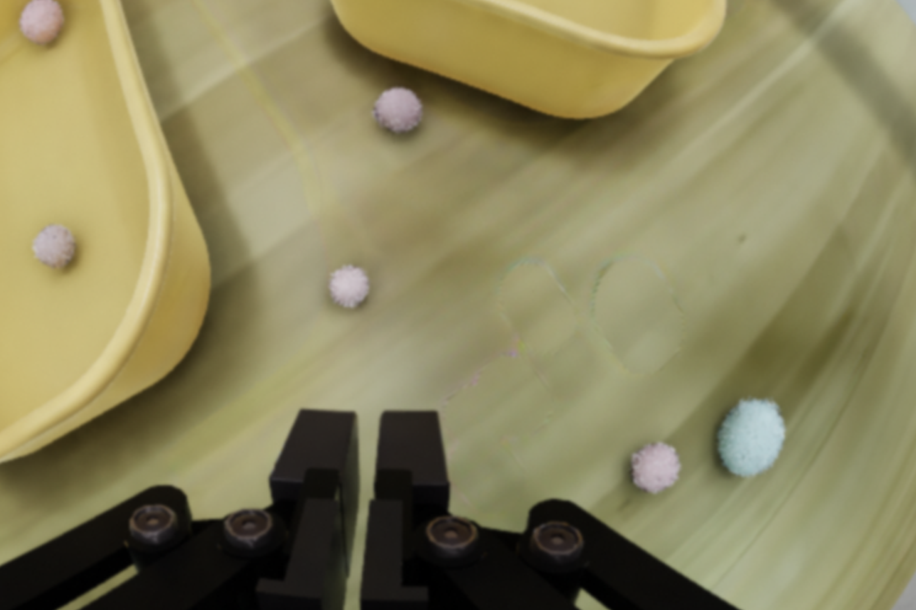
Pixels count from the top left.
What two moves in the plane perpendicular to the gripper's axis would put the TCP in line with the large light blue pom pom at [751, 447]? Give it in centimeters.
Right by 12.6 centimeters; down by 5.0 centimeters.

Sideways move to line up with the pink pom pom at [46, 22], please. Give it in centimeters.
Left by 18.6 centimeters.

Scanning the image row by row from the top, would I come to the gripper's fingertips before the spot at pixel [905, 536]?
Yes.

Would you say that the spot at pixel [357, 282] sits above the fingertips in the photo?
Yes.

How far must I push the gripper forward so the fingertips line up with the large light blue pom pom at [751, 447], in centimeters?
~4.8 centimeters.

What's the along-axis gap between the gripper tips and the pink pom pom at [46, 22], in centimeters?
~14.2 centimeters.

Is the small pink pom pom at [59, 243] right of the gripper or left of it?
Left.

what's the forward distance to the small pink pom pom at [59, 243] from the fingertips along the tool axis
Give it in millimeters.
~88 millimeters.

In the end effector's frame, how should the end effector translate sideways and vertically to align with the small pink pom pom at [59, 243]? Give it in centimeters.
Left by 13.0 centimeters; up by 1.5 centimeters.

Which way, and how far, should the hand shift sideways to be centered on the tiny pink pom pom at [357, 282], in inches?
Left by 0.4 inches.

